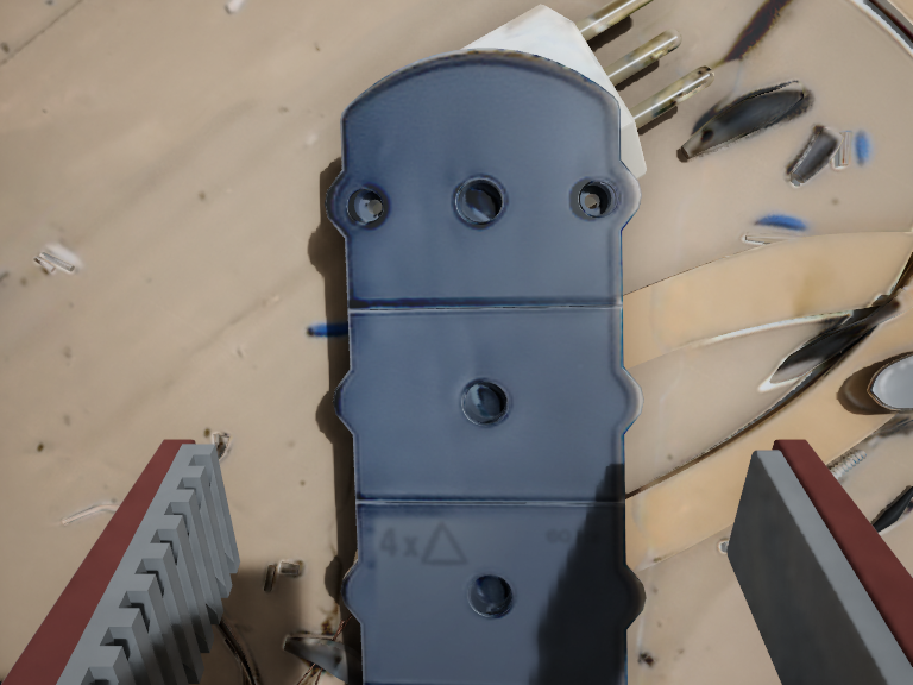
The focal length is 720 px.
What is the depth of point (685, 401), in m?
0.148
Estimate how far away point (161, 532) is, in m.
0.075
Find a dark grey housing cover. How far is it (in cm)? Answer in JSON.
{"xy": [495, 522], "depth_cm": 12.4}
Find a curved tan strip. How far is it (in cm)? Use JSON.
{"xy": [826, 274], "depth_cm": 14.4}
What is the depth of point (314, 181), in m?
0.146
